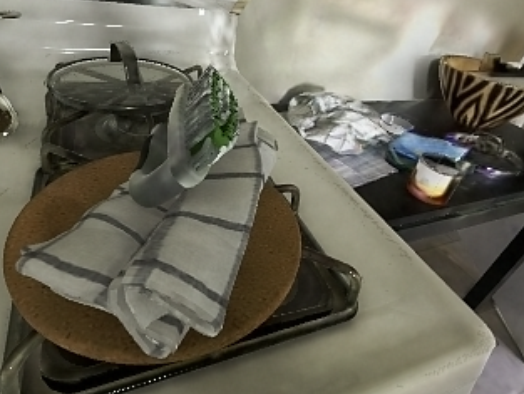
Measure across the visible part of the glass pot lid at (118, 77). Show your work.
Actual span ~ 16.8 cm
Edges: (45, 77), (192, 77)
Span in the image = 192 - 45 = 147 px
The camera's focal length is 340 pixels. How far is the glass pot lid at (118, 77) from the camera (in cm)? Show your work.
Depth = focal length * actual span / span in the image = 340 * 16.8 / 147 = 38.9 cm
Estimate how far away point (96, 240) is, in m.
0.156
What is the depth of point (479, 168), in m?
0.801
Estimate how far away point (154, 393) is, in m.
0.183
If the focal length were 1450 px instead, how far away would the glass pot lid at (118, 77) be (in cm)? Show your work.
Depth = focal length * actual span / span in the image = 1450 * 16.8 / 147 = 165.7 cm
